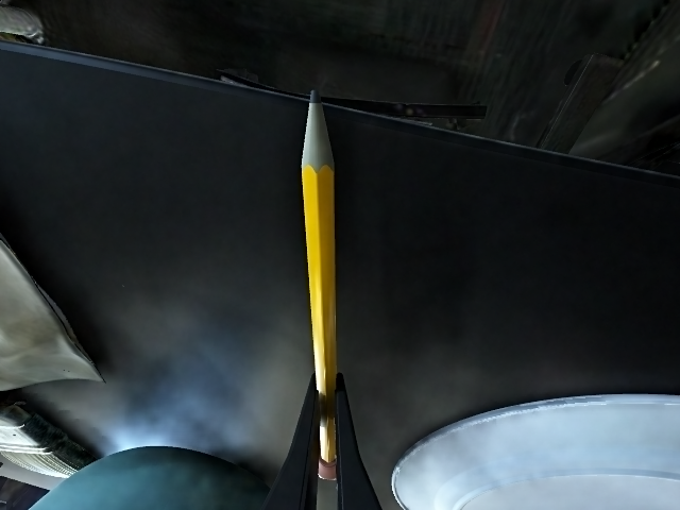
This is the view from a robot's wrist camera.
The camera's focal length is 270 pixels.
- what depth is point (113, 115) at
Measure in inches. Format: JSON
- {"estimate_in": 2.7}
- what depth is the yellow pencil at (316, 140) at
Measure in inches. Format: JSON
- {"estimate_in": 2.2}
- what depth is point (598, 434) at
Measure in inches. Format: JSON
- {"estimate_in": 4.0}
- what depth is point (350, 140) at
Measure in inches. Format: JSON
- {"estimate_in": 2.5}
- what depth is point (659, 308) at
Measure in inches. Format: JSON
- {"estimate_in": 3.1}
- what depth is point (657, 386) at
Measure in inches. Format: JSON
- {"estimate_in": 3.7}
